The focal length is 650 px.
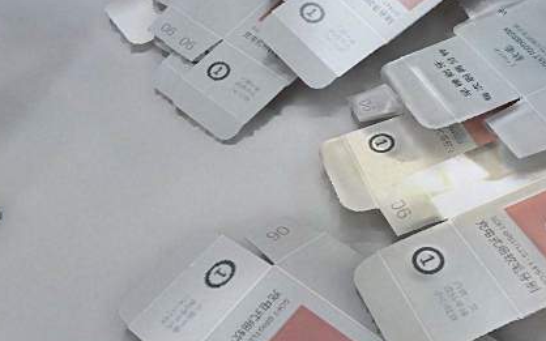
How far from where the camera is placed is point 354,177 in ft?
0.805

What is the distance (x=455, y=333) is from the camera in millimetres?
185

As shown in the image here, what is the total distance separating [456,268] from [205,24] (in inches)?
7.35

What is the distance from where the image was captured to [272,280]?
0.220 metres

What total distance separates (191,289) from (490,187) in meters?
0.112

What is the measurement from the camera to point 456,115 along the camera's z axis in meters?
0.235

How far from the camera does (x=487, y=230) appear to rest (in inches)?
8.26

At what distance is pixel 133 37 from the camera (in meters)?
0.352

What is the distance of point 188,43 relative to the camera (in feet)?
1.067

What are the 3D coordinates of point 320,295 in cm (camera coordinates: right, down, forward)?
(1.6, 4.1, 21.1)

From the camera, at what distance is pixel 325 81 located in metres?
0.281

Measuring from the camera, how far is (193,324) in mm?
218

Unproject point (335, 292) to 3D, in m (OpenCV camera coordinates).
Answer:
(0.021, 0.041, 0.213)

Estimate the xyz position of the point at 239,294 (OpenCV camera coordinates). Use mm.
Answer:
(-11, 42, 220)
